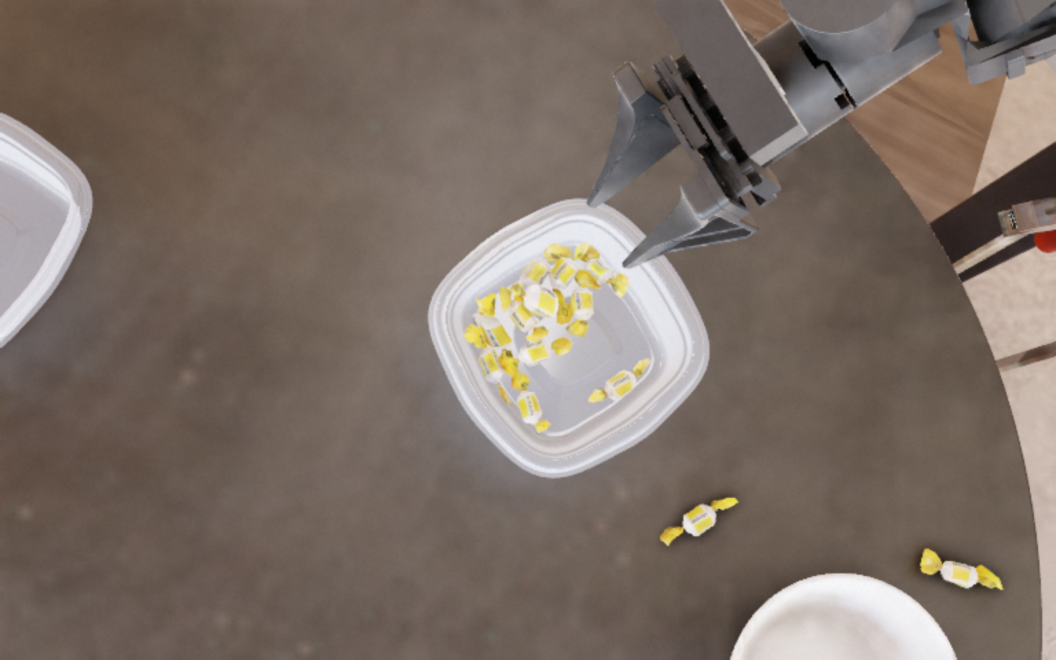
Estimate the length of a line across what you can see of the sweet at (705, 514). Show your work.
Actual size ~ 5.8 cm
Endpoints: (665, 543), (730, 497)
Size in pixels = sqrt((730 - 665)**2 + (543 - 497)**2) = 80 px
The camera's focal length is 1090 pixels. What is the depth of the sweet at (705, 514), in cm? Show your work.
Depth = focal length * actual size / size in pixels = 1090 * 5.8 / 80 = 79.0 cm
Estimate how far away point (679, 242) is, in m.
0.64
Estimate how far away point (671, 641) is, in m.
0.79
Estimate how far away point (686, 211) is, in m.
0.56
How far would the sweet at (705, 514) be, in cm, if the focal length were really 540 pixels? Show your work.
Depth = focal length * actual size / size in pixels = 540 * 5.8 / 80 = 39.1 cm
